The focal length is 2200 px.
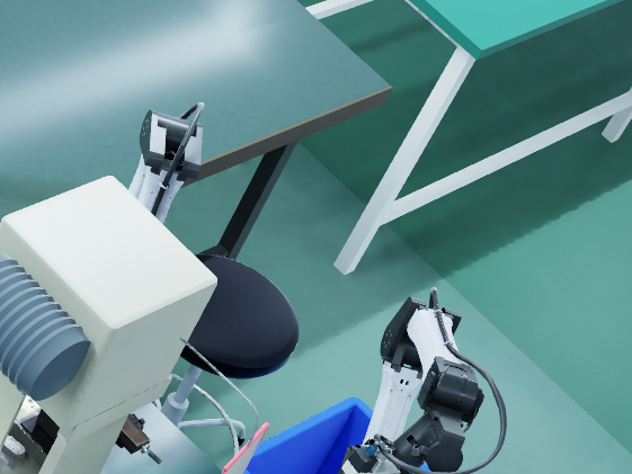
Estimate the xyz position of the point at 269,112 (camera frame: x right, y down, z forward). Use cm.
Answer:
(-9.5, -25.8, 454.2)

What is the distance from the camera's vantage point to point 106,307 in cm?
312.7

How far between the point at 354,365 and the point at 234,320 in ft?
2.932

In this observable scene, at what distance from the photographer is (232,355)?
4.406 metres

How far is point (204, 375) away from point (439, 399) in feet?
5.772

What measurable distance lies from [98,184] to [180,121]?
407 millimetres

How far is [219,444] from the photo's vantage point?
4.937 meters

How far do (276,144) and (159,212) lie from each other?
894 mm

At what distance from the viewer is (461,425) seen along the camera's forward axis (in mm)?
3377

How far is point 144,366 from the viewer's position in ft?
10.780

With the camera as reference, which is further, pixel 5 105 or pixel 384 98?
pixel 384 98

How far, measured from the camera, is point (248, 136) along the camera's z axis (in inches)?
175.23

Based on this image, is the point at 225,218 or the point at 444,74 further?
the point at 225,218

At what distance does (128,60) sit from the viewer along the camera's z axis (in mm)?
4476

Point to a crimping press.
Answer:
(80, 270)

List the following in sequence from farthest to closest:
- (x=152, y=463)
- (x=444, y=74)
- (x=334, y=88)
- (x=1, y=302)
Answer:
(x=444, y=74)
(x=334, y=88)
(x=152, y=463)
(x=1, y=302)

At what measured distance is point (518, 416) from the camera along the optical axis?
542.8 cm

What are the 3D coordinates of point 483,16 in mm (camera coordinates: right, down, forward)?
(393, -517, 5159)
